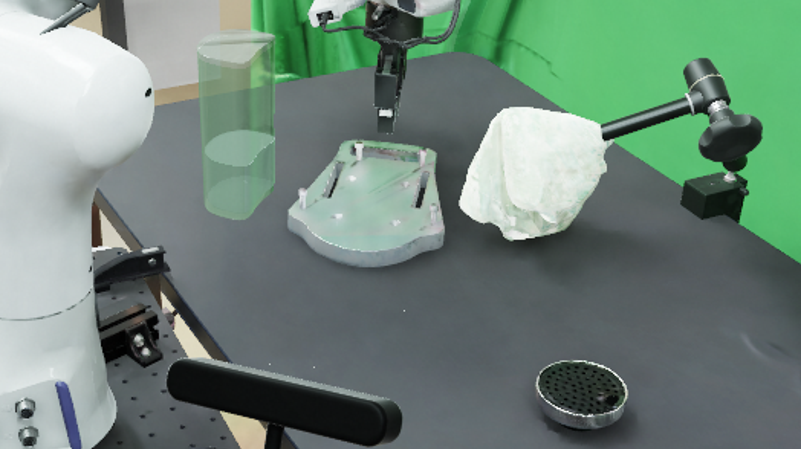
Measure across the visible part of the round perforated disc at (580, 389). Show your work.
Real span ≈ 8.2 cm
Opposite edges: (541, 389), (624, 389)
Apparent span = 624 - 541 = 83 px
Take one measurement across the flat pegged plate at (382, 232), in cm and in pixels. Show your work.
Real span ≈ 18.0 cm
Opposite edges: (293, 203), (440, 203)
Apparent span = 440 - 293 = 147 px
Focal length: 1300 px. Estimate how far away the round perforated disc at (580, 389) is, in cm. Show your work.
Depth = focal length * real span / apparent span = 1300 * 8.2 / 83 = 128.4 cm
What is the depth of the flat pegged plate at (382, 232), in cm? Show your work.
Depth = focal length * real span / apparent span = 1300 * 18.0 / 147 = 159.2 cm
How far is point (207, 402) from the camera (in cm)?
89.7
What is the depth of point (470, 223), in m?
1.616
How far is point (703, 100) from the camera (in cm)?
146.2
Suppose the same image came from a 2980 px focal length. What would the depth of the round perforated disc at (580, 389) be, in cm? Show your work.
Depth = focal length * real span / apparent span = 2980 * 8.2 / 83 = 294.4 cm
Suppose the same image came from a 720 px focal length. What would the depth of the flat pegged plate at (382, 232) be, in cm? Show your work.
Depth = focal length * real span / apparent span = 720 * 18.0 / 147 = 88.2 cm
